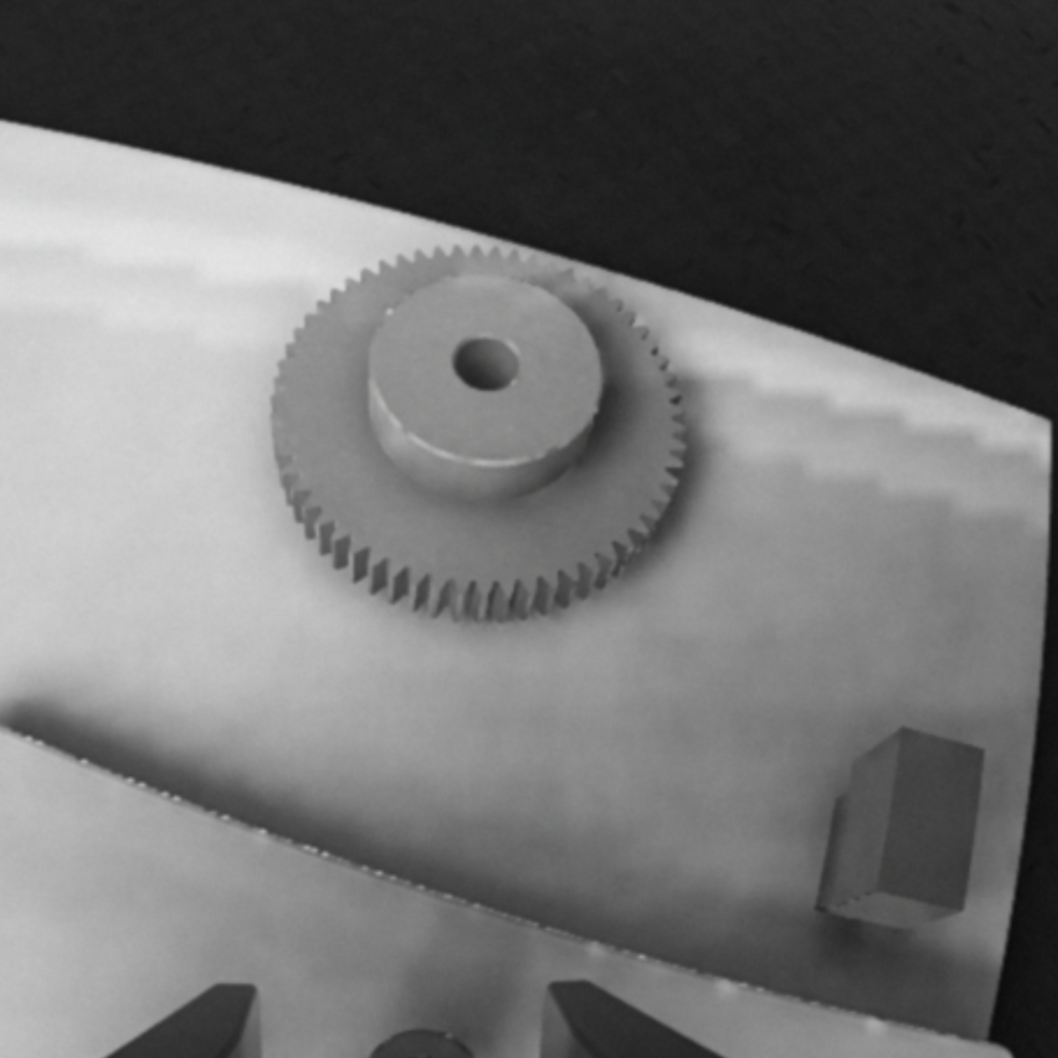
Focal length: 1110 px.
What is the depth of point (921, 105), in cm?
22.4
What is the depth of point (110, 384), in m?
0.178
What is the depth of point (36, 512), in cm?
16.7
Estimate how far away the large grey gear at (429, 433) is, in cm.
16.7
